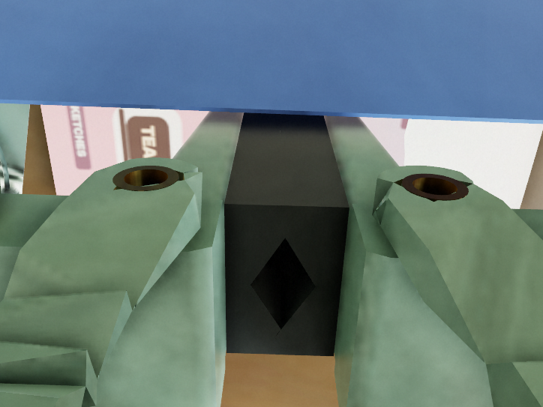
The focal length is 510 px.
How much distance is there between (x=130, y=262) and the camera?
0.037 metres

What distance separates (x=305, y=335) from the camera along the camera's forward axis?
6.4 centimetres

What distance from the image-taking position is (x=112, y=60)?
8.5cm

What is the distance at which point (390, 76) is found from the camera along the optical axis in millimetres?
84

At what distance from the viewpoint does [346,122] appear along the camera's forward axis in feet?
0.268

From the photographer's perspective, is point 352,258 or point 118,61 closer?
point 352,258

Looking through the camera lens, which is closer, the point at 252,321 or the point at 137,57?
the point at 252,321

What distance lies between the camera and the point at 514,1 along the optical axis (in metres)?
0.099

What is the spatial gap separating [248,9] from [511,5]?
0.165ft

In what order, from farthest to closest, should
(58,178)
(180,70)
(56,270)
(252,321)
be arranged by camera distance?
(58,178) > (180,70) > (252,321) > (56,270)

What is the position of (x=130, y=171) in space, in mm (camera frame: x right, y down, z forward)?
(-13, -3, 49)

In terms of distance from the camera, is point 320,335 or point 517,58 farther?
point 517,58

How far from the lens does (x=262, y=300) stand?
62mm

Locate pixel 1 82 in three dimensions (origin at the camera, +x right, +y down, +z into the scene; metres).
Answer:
(-0.042, -0.019, 0.081)

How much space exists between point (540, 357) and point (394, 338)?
0.020 metres

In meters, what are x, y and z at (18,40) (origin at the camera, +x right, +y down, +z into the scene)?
(-0.043, -0.028, 0.087)

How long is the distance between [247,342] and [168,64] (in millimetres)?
47

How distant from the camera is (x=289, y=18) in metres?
0.093

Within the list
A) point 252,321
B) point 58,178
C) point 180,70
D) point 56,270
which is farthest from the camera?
point 58,178

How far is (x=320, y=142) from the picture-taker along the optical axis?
0.076 meters

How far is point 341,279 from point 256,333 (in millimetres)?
13

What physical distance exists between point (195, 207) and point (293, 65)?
0.154 feet
